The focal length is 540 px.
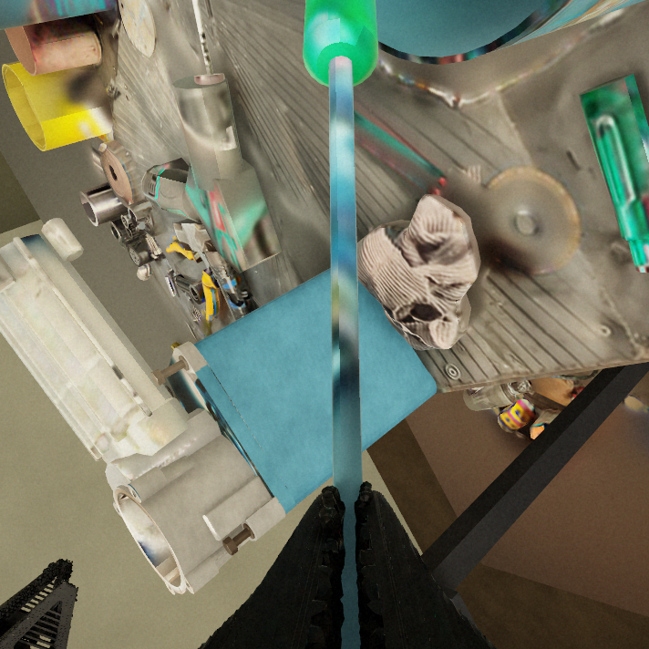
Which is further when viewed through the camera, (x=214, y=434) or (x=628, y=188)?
(x=214, y=434)

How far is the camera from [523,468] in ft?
2.66

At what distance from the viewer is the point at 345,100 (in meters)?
0.11

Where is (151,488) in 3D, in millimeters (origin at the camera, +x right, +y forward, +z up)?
(-110, 345, -104)

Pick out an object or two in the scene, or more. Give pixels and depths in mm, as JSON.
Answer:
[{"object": "cordless drill", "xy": [240, 233], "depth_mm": 507}, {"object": "green screwdriver", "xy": [618, 129], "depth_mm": 235}, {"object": "ribbed cloth rag", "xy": [429, 270], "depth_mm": 341}, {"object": "yellow tub", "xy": [86, 108], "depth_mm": 677}]

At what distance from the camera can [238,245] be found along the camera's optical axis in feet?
1.68

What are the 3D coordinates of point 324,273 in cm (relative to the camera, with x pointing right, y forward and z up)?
(0.0, 44.7, 4.2)

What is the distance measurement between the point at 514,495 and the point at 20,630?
2.043ft

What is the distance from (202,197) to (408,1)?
36.5cm

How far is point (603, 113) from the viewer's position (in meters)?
0.24

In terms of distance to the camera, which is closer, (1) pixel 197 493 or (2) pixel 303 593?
(2) pixel 303 593

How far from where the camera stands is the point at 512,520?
773 millimetres

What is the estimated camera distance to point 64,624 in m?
0.50

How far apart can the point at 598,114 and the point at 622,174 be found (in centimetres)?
2.9

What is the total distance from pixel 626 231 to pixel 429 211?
10.9cm

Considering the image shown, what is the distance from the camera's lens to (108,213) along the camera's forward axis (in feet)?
2.67

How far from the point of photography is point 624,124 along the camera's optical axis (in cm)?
23.3

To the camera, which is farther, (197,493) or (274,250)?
(274,250)
